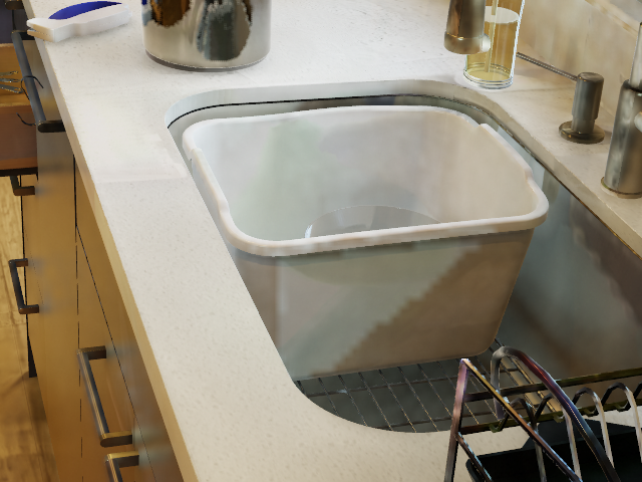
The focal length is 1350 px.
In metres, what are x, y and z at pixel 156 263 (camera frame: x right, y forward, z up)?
(-0.148, 1.221, -0.020)

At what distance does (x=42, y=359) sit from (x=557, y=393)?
167.1 cm

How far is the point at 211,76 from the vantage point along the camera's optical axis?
1621 millimetres

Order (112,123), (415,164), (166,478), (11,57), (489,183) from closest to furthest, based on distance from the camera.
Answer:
1. (166,478)
2. (112,123)
3. (489,183)
4. (415,164)
5. (11,57)

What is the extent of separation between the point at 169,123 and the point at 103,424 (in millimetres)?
359

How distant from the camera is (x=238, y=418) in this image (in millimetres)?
1024

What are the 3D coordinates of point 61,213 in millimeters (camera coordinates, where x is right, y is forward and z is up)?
(-347, 1814, 37)

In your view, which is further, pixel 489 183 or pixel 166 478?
pixel 489 183

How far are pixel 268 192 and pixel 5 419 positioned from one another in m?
1.09

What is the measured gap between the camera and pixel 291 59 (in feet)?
5.54

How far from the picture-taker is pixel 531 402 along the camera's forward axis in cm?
146.1

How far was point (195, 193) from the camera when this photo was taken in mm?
1348

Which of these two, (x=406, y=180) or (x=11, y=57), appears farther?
(x=11, y=57)

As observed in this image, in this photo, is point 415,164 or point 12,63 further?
point 12,63

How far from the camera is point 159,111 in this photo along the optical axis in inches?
59.82

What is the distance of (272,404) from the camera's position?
1.04 metres

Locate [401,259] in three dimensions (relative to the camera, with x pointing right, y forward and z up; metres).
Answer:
(0.084, 1.403, -0.019)

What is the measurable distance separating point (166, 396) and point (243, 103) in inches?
24.54

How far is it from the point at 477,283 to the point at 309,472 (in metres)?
0.53

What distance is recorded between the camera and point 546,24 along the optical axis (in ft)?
5.70

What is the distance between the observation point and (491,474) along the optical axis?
92.3 cm

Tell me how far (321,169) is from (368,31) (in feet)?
0.82

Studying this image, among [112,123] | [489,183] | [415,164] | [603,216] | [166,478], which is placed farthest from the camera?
[415,164]
